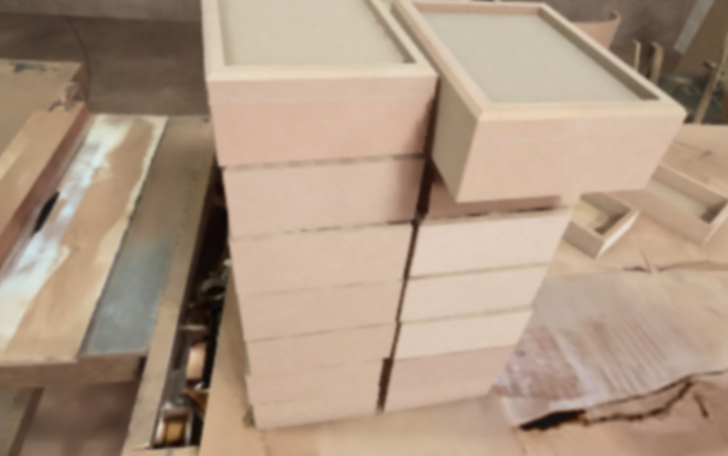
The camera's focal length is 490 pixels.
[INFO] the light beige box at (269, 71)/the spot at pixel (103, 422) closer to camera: The light beige box at (269, 71)
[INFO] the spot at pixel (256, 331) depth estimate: 0.400 m
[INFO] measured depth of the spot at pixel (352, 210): 0.340 m
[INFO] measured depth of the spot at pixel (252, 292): 0.370 m
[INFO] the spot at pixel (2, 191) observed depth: 0.735 m
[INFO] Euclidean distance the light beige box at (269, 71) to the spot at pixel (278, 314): 0.199 m
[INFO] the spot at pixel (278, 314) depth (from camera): 0.392 m
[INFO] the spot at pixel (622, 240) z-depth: 0.810 m
